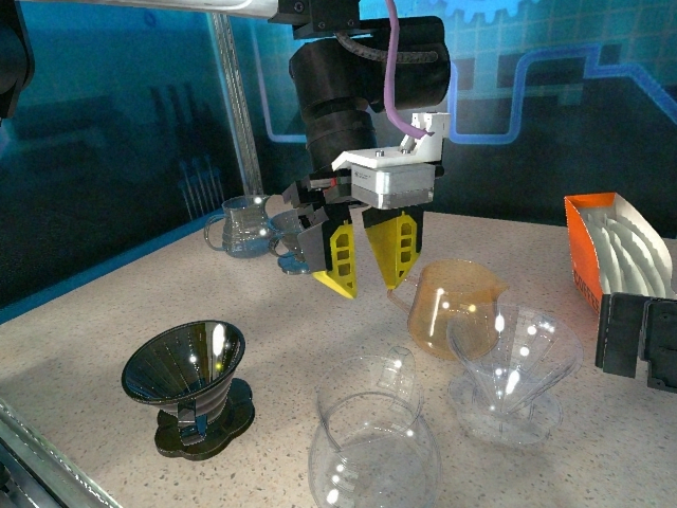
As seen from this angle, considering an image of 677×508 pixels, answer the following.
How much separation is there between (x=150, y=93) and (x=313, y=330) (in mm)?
648

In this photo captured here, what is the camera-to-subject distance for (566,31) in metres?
0.599

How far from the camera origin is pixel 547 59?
62.6cm

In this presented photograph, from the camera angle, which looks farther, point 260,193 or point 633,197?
point 260,193

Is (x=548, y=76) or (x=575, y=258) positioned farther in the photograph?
(x=548, y=76)

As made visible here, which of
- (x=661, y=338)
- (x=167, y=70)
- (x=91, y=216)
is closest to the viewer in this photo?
(x=661, y=338)

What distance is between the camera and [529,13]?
0.613 metres

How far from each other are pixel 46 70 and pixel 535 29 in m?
0.817

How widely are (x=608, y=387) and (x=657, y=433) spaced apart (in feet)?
0.171

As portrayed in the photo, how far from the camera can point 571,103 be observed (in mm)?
633

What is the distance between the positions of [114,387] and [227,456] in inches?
7.21

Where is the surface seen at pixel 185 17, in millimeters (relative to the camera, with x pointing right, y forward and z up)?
(-338, 843, 523)

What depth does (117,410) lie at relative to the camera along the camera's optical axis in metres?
0.404

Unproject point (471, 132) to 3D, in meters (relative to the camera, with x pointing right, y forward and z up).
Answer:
(0.255, 0.733, 0.233)

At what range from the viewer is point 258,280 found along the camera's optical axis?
0.623 meters

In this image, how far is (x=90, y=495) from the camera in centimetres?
35.3

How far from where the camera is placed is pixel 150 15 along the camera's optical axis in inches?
30.63
